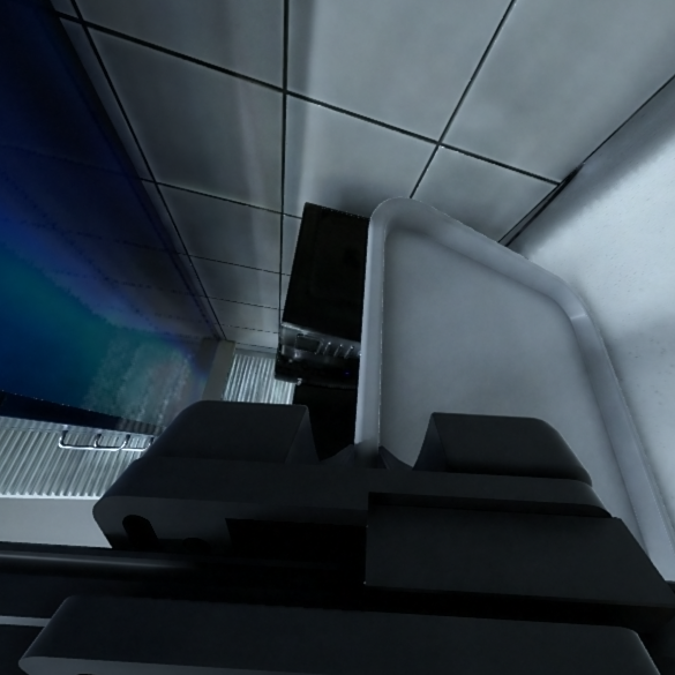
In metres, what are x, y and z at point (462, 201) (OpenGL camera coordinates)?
(0.211, 0.226, -0.427)

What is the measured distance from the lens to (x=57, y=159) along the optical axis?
344mm

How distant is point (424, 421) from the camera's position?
181 millimetres

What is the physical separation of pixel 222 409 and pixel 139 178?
0.590 metres

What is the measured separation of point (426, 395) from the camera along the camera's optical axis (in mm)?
188

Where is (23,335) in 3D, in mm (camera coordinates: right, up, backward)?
(-332, 8, -362)

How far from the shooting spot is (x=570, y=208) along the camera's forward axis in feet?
1.155

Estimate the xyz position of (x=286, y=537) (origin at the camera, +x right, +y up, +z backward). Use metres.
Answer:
(-0.006, -0.025, -0.041)

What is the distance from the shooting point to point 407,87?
297 mm

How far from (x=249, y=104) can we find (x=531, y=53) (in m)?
0.320

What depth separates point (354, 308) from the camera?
0.344 meters

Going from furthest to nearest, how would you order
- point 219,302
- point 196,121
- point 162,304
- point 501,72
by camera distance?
point 219,302 > point 162,304 > point 196,121 > point 501,72

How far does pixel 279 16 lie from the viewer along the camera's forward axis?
0.869ft

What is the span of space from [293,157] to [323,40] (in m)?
0.145

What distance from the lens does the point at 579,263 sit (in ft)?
1.088

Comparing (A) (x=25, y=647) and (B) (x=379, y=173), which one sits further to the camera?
(B) (x=379, y=173)

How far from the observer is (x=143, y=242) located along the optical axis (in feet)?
1.770

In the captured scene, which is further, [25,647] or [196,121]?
[196,121]

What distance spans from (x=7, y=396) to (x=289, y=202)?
0.398 meters

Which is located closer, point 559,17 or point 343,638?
point 343,638

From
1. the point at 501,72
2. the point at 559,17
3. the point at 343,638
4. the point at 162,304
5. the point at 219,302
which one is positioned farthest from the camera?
the point at 219,302

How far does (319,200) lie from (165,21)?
0.819ft

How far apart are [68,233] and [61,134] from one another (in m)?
0.108
